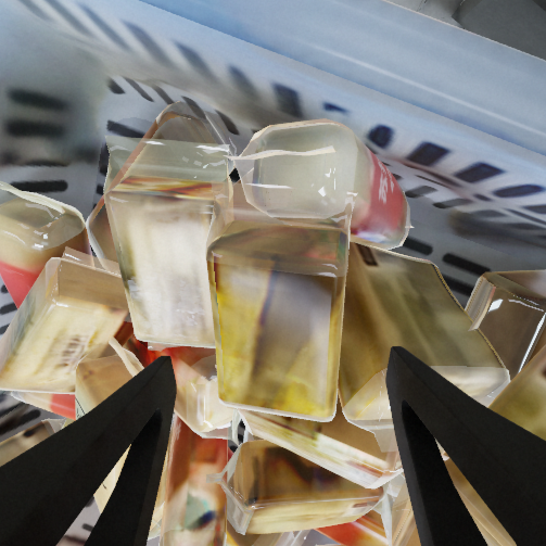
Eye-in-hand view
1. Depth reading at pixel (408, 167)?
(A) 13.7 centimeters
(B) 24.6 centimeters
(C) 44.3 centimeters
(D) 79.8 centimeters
A
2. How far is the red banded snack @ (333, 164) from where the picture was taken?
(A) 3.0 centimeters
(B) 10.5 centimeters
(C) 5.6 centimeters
B
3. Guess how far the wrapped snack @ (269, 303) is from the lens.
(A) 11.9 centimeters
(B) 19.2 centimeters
A
